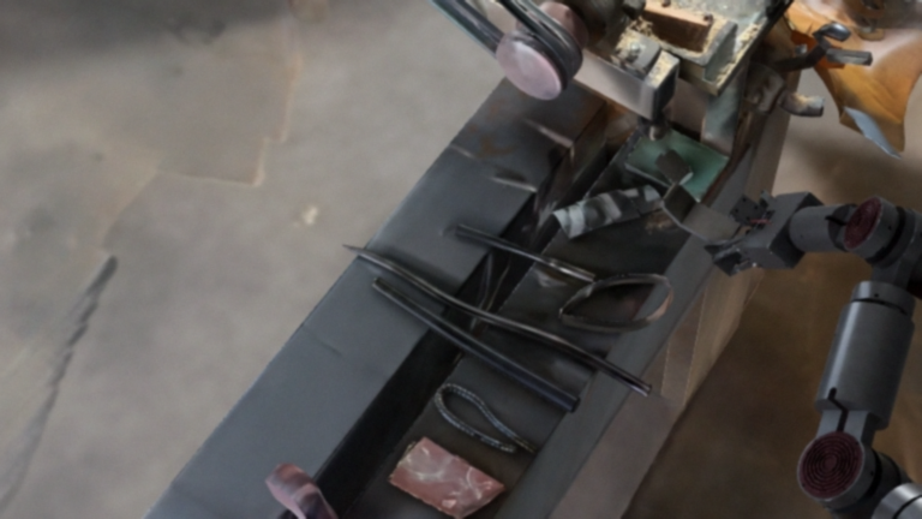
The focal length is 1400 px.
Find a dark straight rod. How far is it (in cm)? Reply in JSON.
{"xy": [561, 399], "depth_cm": 176.0}
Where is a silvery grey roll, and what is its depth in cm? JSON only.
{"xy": [639, 197], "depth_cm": 188.9}
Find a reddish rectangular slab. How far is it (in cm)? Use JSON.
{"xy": [442, 491], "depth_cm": 170.9}
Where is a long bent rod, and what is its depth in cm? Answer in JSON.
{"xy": [367, 254], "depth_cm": 189.3}
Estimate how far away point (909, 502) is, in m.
1.29
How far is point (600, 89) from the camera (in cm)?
173.1
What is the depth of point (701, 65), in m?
1.67
